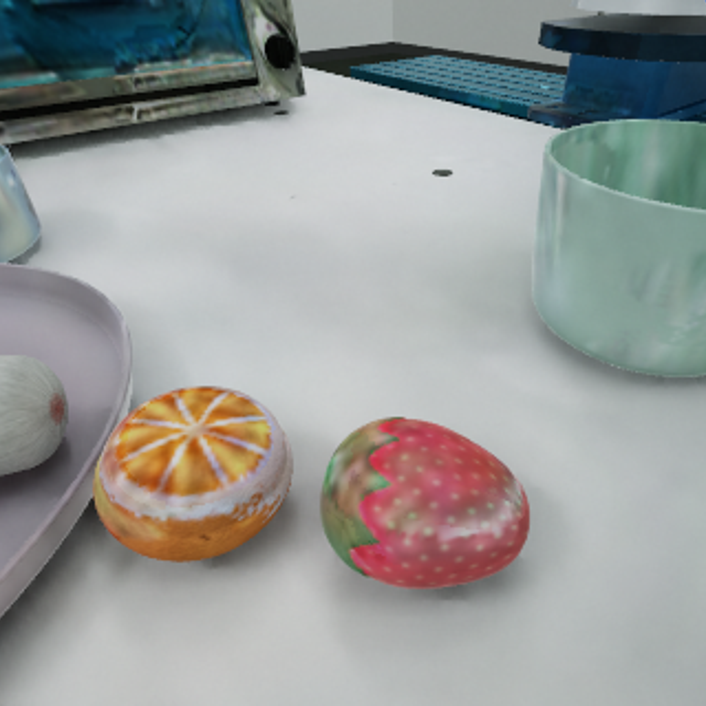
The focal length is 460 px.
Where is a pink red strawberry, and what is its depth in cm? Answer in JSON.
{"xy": [407, 497], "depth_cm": 11.6}
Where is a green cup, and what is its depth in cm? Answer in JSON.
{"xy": [623, 215], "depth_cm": 16.7}
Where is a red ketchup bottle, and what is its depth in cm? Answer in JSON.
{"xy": [9, 411], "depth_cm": 14.4}
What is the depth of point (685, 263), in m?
0.17
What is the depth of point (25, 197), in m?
0.30
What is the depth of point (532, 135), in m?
0.51
